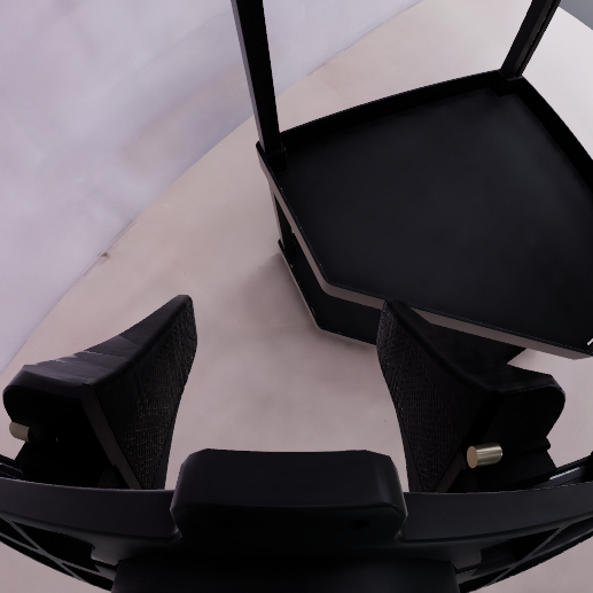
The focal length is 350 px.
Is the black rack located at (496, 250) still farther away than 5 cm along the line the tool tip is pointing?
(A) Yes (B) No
A
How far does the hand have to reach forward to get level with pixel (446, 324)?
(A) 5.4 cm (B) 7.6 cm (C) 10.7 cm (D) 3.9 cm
D
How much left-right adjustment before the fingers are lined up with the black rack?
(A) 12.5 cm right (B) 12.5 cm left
A
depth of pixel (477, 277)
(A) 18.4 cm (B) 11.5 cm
A
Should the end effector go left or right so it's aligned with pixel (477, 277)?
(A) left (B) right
B
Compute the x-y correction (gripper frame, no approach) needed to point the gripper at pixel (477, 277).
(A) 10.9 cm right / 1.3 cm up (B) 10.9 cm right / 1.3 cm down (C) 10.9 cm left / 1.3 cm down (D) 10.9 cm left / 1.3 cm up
B
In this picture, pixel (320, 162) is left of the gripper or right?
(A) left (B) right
B
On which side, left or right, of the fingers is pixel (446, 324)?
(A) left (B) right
B
